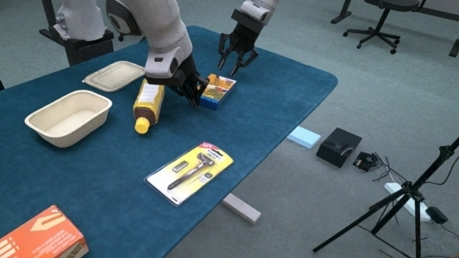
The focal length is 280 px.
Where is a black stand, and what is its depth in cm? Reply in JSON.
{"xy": [446, 150], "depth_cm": 94.0}
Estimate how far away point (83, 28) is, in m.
1.042
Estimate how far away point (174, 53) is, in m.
0.593
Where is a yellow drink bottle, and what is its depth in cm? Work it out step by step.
Position in the image: (146, 98)
Edges: (136, 98), (160, 106)
Span in the image = √((160 − 136)² + (106 − 98)²) = 25 px
Actual span ≈ 6.3 cm
Distance from the camera = focal length × actual span ÷ span in the image = 280 × 6.3 ÷ 25 = 70.6 cm
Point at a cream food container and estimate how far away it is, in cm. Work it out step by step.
Position in the image: (58, 120)
Edges: (40, 135), (108, 99)
Span in the image = √((108 − 40)² + (135 − 99)²) = 77 px
Actual span ≈ 18.9 cm
Distance from the camera = focal length × actual span ÷ span in the image = 280 × 18.9 ÷ 77 = 68.7 cm
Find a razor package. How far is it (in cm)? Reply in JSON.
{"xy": [190, 175], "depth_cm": 60.0}
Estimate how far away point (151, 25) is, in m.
0.551
